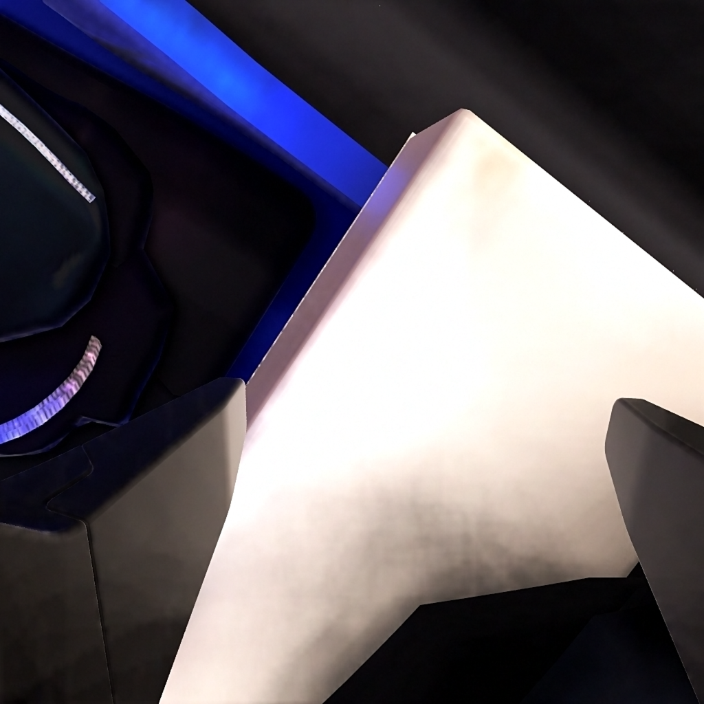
gripper has to go right for the spot at (28, 331)? (Y/N)
N
Is the spot at (65, 157) on the gripper's right or left side?
left
On which side, left or right, of the fingers is the spot at (489, 640)?
right
